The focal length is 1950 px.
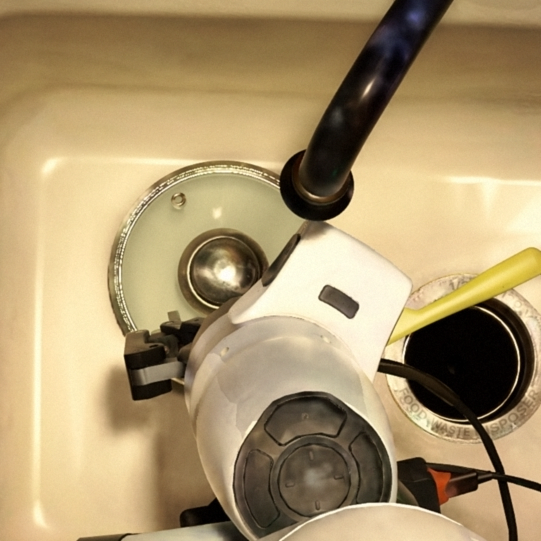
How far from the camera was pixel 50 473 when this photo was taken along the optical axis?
1298 millimetres

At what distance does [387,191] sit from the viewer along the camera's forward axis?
1335mm

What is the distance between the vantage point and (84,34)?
3.875ft

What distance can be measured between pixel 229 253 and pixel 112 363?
116 millimetres

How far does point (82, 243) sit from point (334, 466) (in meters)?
0.52

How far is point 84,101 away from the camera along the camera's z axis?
1.30 metres

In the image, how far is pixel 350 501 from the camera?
2.740ft

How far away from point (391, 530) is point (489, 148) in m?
0.75

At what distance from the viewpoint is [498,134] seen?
1.32 metres

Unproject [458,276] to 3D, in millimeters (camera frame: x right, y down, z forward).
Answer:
(128, 4, 1330)

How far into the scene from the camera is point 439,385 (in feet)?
3.38

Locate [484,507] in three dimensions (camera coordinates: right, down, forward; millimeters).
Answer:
(143, 159, 1310)

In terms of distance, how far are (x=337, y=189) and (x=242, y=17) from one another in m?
0.30

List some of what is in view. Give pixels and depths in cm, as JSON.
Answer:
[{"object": "yellow utensil", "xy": [511, 267], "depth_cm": 132.1}, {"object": "faucet spout", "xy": [344, 119], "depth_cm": 84.4}]

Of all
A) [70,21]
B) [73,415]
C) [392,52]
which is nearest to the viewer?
[392,52]

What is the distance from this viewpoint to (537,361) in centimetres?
132.5

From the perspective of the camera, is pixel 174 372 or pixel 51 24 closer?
pixel 174 372

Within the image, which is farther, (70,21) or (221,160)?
(221,160)
